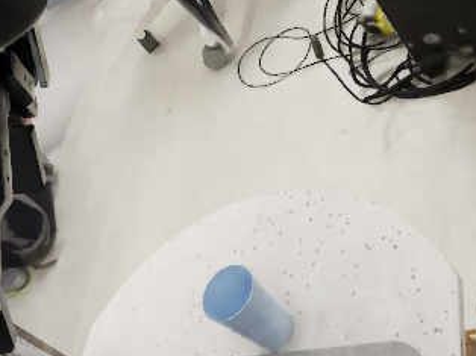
From the image, the width of the blue cup near x=267, y=320 is estimated at 4 centimeters.
From where the picture was taken, the blue cup near x=267, y=320 is about 55 centimeters away.
Judging from the image, the blue cup near x=267, y=320 is about 8 centimeters long.
